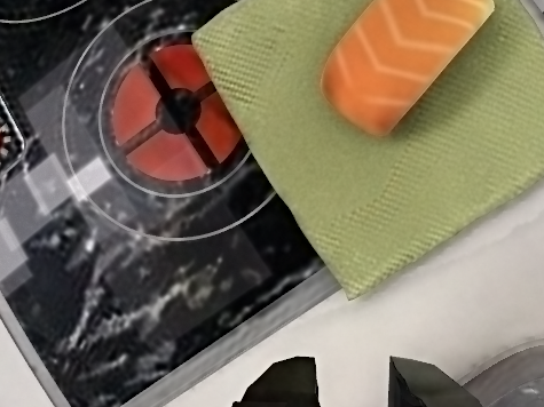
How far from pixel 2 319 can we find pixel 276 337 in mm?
106

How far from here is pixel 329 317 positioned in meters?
0.200

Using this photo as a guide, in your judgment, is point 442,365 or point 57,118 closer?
point 442,365

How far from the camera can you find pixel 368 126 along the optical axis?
0.595 ft

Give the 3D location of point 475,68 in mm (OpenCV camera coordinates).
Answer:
(68, -47, 191)

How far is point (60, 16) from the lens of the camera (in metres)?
0.217

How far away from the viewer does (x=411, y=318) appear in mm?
196

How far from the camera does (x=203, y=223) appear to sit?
20.3 centimetres

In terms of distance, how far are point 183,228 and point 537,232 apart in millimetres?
122

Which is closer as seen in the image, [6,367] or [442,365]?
[442,365]

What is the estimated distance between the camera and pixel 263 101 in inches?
7.86

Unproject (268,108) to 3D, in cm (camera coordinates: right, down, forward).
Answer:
(-0.1, -3.2, 19.9)

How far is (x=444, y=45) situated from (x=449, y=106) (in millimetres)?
29

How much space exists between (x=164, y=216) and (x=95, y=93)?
5.3 centimetres

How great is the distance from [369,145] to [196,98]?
0.062 metres

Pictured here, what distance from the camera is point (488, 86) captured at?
190 mm

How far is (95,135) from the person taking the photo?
211 mm

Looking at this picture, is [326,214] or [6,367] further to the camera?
[6,367]

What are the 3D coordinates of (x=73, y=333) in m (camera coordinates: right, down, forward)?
(-0.073, 0.046, 0.207)

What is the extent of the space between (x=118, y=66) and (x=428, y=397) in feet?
0.518

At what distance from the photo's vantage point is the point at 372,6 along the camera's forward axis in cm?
17.2
